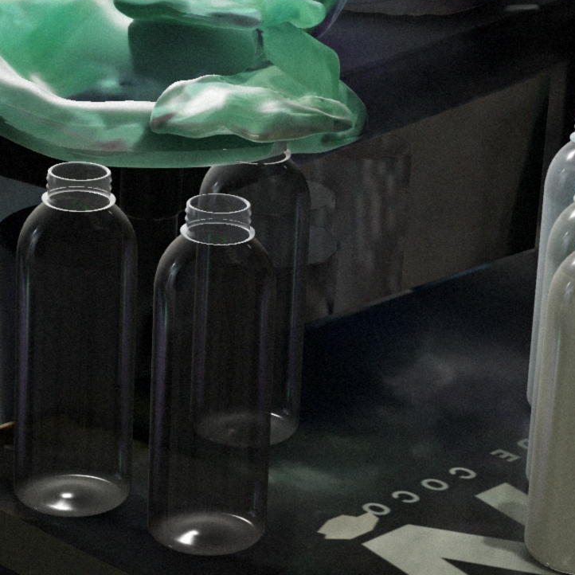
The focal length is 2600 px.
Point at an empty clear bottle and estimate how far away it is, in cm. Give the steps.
Location: (54, 352)
Opposite edges: (69, 516), (80, 161)
Apparent size = sqrt((80 - 69)**2 + (516 - 161)**2) = 355 px
Real size ~ 20.4 cm
Depth = focal length * real size / apparent size = 2600 * 20.4 / 355 = 149.4 cm
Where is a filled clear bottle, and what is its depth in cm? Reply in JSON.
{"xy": [571, 469], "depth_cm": 144.4}
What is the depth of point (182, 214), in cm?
190.9
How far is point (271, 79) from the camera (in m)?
1.574
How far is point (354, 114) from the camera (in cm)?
167.1
